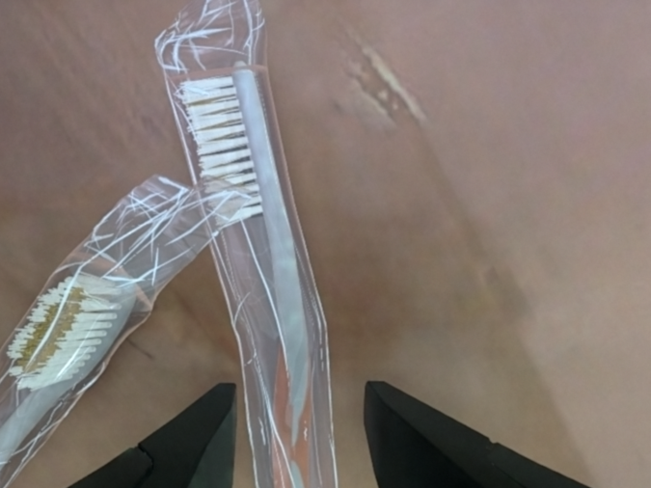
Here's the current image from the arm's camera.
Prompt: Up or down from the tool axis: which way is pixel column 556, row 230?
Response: Up

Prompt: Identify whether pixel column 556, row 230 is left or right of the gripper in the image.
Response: Right

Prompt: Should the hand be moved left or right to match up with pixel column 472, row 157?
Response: Right

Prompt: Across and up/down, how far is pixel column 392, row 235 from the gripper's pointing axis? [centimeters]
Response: Right by 2.3 centimeters and up by 3.7 centimeters

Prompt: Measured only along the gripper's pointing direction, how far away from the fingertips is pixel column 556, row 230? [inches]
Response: 0.6 inches

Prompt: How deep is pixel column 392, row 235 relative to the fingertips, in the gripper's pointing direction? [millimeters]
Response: 16 millimeters

